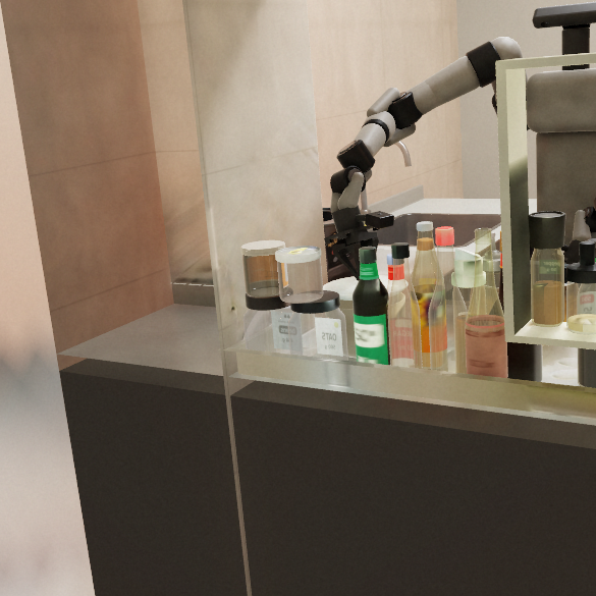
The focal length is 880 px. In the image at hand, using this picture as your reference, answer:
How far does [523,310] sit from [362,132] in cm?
62.7

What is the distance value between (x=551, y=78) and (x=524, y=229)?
700 mm

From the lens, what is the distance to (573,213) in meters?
2.051

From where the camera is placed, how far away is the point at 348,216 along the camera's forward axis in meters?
1.756

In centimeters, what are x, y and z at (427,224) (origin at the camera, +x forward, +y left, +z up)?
(154.5, -22.7, 12.8)

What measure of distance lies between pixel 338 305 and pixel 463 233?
67.20 inches

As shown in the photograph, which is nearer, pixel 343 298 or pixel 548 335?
pixel 548 335

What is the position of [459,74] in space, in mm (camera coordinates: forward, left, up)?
(2005, -368, 507)

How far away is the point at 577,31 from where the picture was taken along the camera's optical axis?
6.426 ft

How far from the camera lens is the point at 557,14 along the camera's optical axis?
196.4cm

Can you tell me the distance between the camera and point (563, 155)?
6.652 ft

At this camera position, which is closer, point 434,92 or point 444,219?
point 434,92

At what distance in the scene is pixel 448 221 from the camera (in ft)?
10.701

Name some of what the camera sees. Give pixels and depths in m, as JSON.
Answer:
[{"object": "black top glass bottle", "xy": [405, 305], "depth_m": 1.525}, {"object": "pale spice shelf", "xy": [515, 245], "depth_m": 1.382}, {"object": "clear jar", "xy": [300, 265], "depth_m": 1.592}, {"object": "clear glass bottle", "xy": [489, 339], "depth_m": 1.453}, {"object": "black top spice jar", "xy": [595, 314], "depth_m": 1.357}, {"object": "pepper grinder", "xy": [545, 298], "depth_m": 1.408}]

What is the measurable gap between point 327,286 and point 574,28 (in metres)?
0.834

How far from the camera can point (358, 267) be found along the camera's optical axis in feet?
5.776

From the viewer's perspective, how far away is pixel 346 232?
1732 millimetres

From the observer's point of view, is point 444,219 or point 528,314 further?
point 444,219
